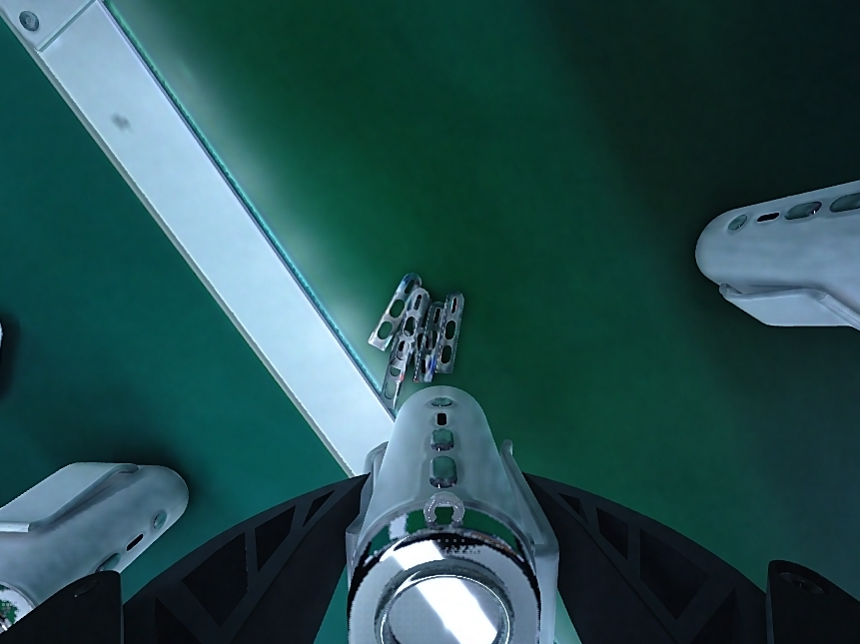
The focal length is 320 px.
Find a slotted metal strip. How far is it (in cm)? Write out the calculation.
Pixel: (375, 339)
Edges: (376, 346), (416, 273)
Size in pixels = sqrt((416 - 376)^2 + (346 - 273)^2) = 83 px
Actual size: about 4.5 cm
Distance from the camera = focal length * actual size / size in pixels = 320 * 4.5 / 83 = 17.3 cm
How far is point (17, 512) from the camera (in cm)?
14.1
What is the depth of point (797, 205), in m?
0.123
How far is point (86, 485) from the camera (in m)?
0.156
